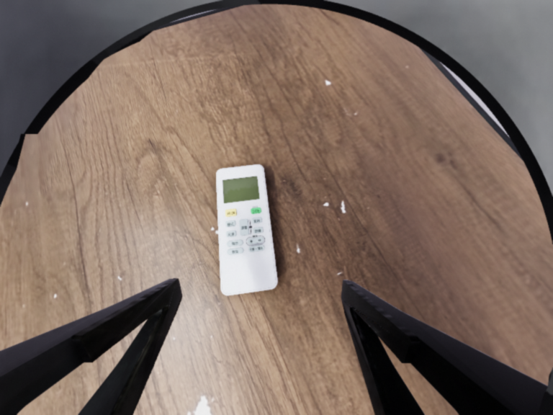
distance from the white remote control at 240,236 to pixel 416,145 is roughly 9.8 inches
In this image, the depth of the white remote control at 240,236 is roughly 6.3 inches.
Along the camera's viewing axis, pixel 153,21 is 0.4 inches out.
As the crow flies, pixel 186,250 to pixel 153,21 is 7.7 inches.
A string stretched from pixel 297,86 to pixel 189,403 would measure 14.7 inches.
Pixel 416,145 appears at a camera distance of 8.2 inches.
